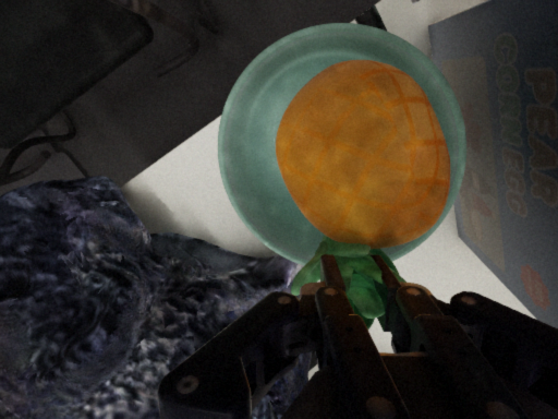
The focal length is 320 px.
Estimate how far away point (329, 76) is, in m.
0.14
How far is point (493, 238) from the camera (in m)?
0.24
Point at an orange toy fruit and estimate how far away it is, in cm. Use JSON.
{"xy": [331, 144], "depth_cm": 13.8}
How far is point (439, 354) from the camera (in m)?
0.09
